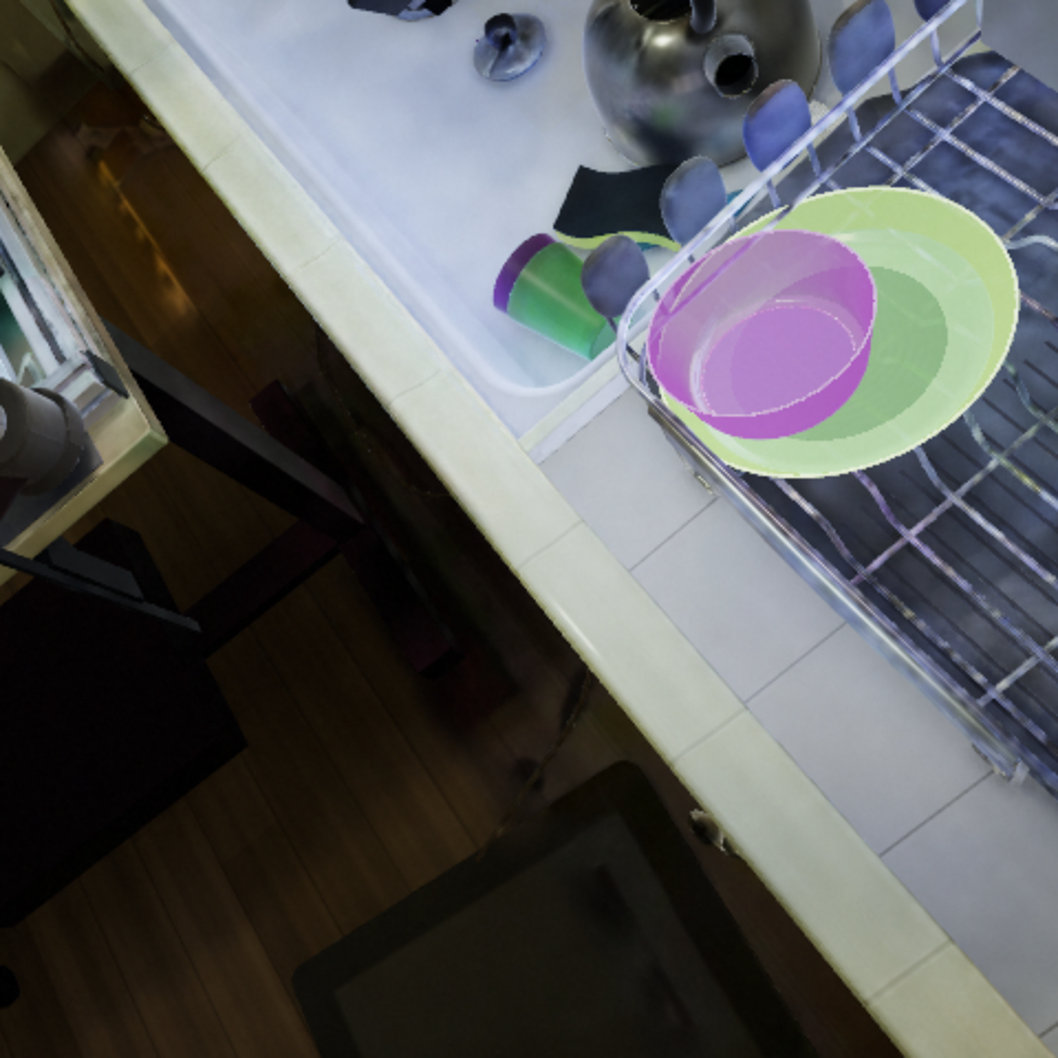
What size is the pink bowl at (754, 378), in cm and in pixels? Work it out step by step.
Physical span ~ 12.3 cm
Edge pixels: (703, 420), (833, 238)
Span in the image = sqrt((833 - 703)**2 + (420 - 238)**2) = 224 px
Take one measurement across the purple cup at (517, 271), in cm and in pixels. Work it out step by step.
Physical span ~ 7.2 cm
Edge pixels: (494, 306), (543, 233)
Span in the image = sqrt((543 - 494)**2 + (306 - 233)**2) = 88 px
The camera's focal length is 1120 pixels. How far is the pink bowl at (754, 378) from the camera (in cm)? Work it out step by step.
Depth = focal length * physical span / span in the image = 1120 * 12.3 / 224 = 61.5 cm
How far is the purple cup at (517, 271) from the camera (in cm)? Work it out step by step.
Depth = focal length * physical span / span in the image = 1120 * 7.2 / 88 = 91.6 cm
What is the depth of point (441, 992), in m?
1.602
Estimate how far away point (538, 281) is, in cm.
92.3
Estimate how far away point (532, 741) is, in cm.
165.6
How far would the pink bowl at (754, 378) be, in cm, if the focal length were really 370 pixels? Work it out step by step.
Depth = focal length * physical span / span in the image = 370 * 12.3 / 224 = 20.3 cm
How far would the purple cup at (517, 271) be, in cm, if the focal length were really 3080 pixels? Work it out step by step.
Depth = focal length * physical span / span in the image = 3080 * 7.2 / 88 = 252.0 cm
